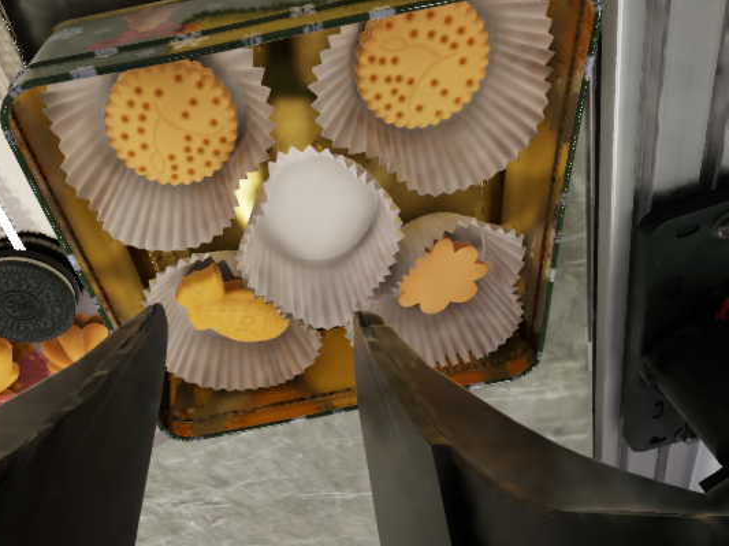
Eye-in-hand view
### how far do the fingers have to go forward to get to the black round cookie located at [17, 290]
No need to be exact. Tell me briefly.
Close to 6 cm.

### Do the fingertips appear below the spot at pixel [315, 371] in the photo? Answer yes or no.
No.

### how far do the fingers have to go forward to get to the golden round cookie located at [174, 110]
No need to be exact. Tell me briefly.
Close to 9 cm.

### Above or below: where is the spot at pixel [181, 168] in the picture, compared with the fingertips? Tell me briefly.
In the picture, the spot at pixel [181, 168] is above the fingertips.

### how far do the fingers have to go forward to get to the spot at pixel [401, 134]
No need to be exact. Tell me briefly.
Close to 10 cm.

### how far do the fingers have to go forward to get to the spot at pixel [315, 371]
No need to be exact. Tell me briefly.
Close to 5 cm.

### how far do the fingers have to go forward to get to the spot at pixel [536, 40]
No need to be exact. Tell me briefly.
Close to 9 cm.

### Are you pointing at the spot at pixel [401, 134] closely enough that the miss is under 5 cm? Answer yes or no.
No

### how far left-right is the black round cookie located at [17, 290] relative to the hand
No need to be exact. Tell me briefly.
About 11 cm left, I think.

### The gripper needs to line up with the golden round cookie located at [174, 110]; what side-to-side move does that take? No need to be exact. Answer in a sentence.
It's 3 cm left.

